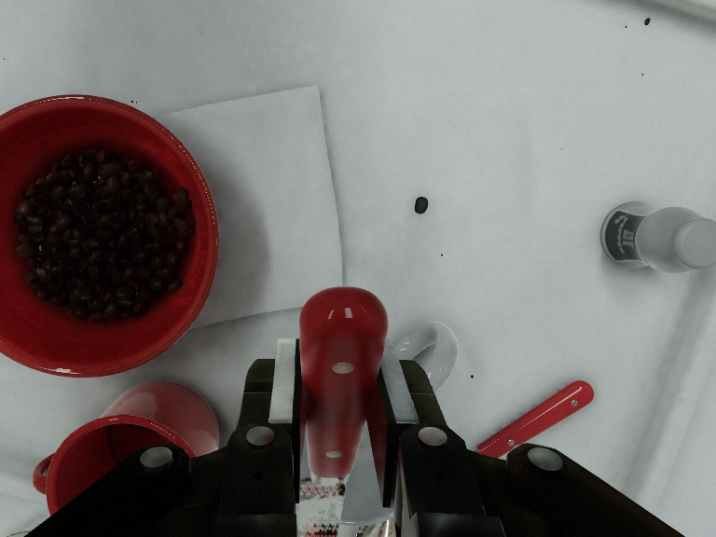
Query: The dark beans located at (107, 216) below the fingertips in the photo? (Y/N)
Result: N.
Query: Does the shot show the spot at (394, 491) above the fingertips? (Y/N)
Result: N.
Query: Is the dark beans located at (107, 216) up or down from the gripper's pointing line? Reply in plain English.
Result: It's down.
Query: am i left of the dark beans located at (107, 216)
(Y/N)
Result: N
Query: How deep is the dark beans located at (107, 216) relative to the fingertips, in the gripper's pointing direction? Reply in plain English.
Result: That'd be 0.212 meters.
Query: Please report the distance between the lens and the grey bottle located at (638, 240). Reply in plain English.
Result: Estimated at 0.334 meters.
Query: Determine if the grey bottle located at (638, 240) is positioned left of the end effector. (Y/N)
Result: N
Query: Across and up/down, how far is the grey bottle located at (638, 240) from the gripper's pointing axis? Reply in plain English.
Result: Go 0.190 meters right and 0.024 meters down.
